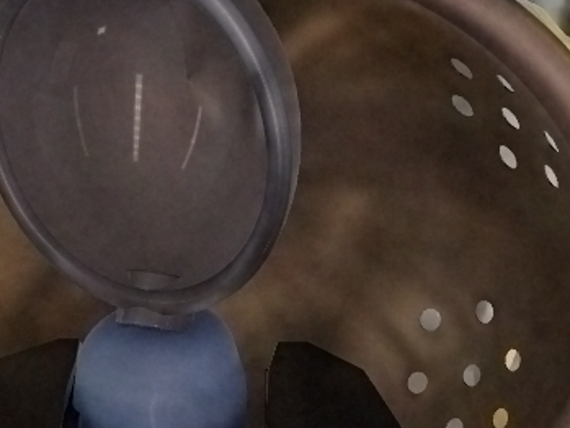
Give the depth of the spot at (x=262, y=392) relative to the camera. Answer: 162 mm
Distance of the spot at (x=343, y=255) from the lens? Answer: 154 mm
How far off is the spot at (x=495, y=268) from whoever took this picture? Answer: 143 mm
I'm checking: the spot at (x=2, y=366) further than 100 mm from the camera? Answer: yes
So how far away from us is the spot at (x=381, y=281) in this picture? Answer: 154 mm
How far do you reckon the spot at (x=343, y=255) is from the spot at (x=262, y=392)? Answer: 24 mm
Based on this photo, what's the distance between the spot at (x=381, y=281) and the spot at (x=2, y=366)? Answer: 52 mm
